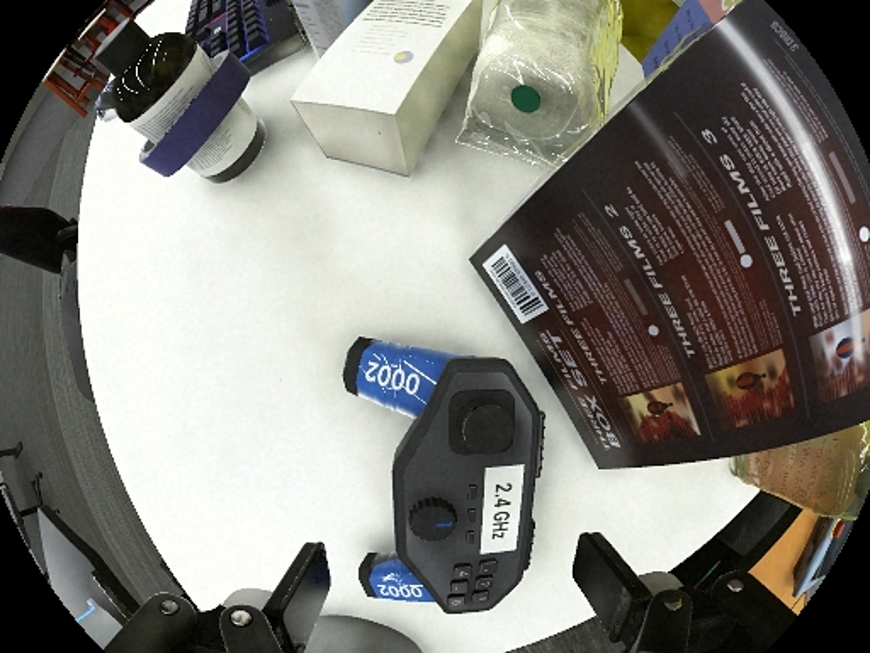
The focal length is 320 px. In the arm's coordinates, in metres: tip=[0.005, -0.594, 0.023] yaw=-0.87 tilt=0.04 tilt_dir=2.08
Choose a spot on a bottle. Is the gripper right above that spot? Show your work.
Bottle: at (225, 136)
Spot straight below the gripper: (453, 525)
Offset right in the image ≈ -0.135 m
Offset up in the image ≈ 0.197 m
Image right, in the arm's axes = (cos(yaw), sin(yaw)) = (cos(-0.87), sin(-0.87)) = (0.645, -0.764)
Image up, in the arm's axes = (-sin(yaw), cos(yaw)) = (0.764, 0.645)
Move = offset right * image right + offset up * image up = -0.135 * (0.645, -0.764) + 0.197 * (0.764, 0.645) = (0.063, 0.230) m
Target = tip + move = (0.005, -0.594) + (0.063, 0.230) = (0.068, -0.364) m
Length of the move = sqrt(0.063^2 + 0.230^2) = 0.238 m
Lined up (within 0.02 m)? 0.238 >= 0.02, so no
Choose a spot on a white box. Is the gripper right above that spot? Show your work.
White box: at (371, 70)
Spot straight below the gripper: (453, 525)
Offset right in the image ≈ -0.038 m
Offset up in the image ≈ 0.202 m
Image right, in the arm's axes = (cos(yaw), sin(yaw)) = (cos(-0.87), sin(-0.87)) = (0.645, -0.764)
Image up, in the arm's axes = (-sin(yaw), cos(yaw)) = (0.764, 0.645)
Move = offset right * image right + offset up * image up = -0.038 * (0.645, -0.764) + 0.202 * (0.764, 0.645) = (0.130, 0.159) m
Target = tip + move = (0.005, -0.594) + (0.130, 0.159) = (0.135, -0.435) m
Length of the move = sqrt(0.130^2 + 0.159^2) = 0.205 m
Lined up (within 0.02 m)? 0.205 >= 0.02, so no
